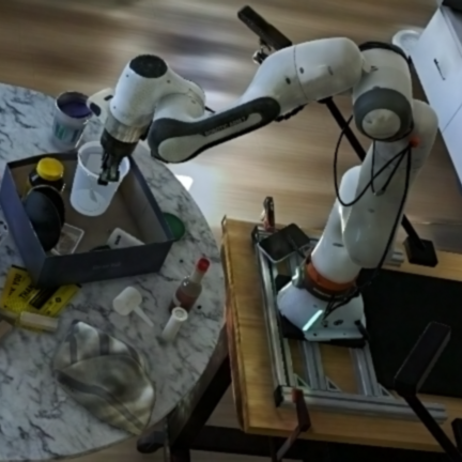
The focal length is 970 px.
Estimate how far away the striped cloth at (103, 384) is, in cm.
194.0
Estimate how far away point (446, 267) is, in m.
2.62
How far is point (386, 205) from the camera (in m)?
1.93
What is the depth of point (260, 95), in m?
1.77
